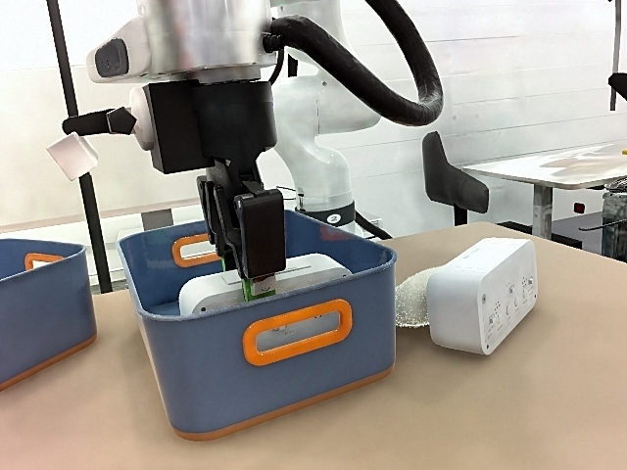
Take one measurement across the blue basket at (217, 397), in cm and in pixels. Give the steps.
True span ≈ 18.3 cm
Edge pixels: (145, 344), (394, 274)
Apparent span = √((394 - 145)² + (344 - 274)²) = 259 px
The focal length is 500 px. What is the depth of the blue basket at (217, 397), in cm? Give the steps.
Distance = focal length × true span / apparent span = 500 × 18.3 / 259 = 35.3 cm
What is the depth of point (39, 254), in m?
0.563
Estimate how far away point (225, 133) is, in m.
0.323
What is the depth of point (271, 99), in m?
0.353
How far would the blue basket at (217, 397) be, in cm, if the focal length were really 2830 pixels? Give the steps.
Distance = focal length × true span / apparent span = 2830 × 18.3 / 259 = 200.0 cm
